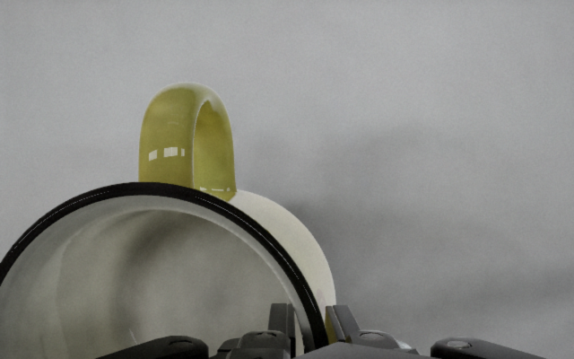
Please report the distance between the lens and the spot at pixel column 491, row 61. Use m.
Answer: 0.255 m.
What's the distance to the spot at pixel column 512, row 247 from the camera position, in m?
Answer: 0.256 m.
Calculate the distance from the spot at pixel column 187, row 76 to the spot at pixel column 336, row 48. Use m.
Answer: 0.069 m.
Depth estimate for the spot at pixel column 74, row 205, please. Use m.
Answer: 0.155 m.
